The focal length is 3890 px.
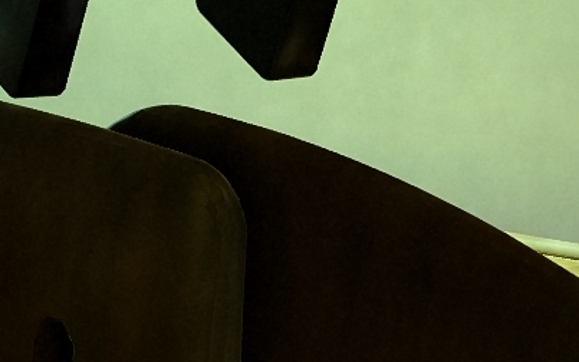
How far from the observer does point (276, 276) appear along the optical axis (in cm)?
40.3

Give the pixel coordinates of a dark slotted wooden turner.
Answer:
[155, 335]

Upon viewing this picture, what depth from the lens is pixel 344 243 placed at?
0.398 meters

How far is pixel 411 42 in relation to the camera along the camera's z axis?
3.652ft

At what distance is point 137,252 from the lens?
40.0 centimetres

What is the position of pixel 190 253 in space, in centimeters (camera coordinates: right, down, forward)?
(-1.0, 0.7, 39.6)

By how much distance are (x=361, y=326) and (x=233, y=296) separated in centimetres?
1.4

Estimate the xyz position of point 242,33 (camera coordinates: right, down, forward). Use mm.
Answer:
(-6, -20, 518)

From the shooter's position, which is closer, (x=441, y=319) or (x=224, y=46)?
(x=441, y=319)

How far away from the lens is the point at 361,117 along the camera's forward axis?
3.689 ft

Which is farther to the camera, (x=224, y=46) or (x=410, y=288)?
(x=224, y=46)

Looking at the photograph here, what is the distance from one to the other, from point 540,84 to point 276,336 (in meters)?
0.701

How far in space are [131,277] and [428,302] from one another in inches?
1.22

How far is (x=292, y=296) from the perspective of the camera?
15.84 inches

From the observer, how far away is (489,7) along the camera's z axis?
110.1 centimetres

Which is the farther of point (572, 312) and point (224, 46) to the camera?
point (224, 46)

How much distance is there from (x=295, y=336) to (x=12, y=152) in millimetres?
37

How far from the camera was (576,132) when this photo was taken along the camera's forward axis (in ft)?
3.606
